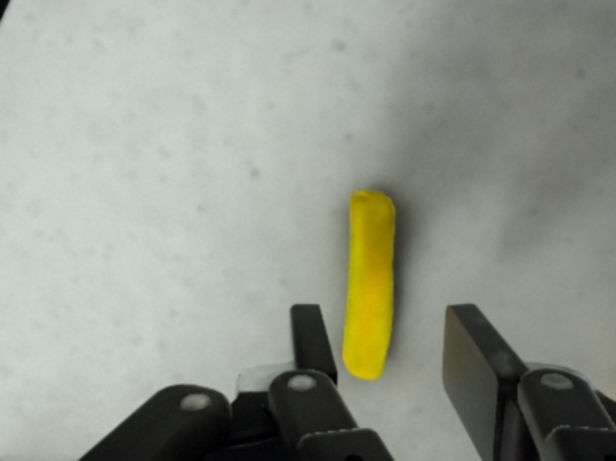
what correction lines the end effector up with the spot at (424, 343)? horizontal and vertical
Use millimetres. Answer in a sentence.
Getting the TCP in line with the spot at (424, 343) takes 21 mm right and 19 mm down.
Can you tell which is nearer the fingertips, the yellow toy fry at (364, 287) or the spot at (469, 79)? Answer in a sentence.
The hand is nearer to either the yellow toy fry at (364, 287) or the spot at (469, 79), and that one is the yellow toy fry at (364, 287).
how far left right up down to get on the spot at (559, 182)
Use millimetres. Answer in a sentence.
The lateral and vertical move bringing the gripper in line with the spot at (559, 182) is 56 mm right and 30 mm up.
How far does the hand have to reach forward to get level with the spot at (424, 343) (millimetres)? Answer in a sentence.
In the pointing direction, the distance still to close between the jaws and the spot at (424, 343) is 40 mm.
